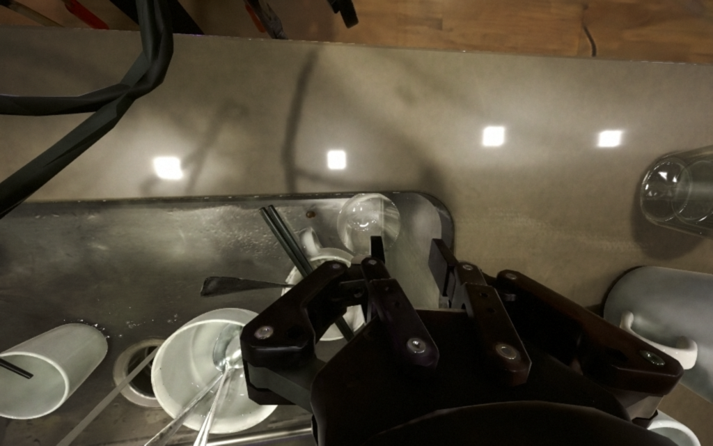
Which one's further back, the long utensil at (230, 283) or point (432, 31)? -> Point (432, 31) is the more distant one.
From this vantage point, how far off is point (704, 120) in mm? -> Roughly 195mm.
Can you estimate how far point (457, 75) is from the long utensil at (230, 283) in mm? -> It's about 258mm.
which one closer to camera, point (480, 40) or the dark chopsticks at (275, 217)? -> The dark chopsticks at (275, 217), by the look of it.
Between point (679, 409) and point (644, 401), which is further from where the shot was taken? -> Point (679, 409), by depth.
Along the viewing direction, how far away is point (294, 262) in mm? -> About 269mm from the camera.
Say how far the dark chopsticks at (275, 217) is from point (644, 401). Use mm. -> I get 262mm.
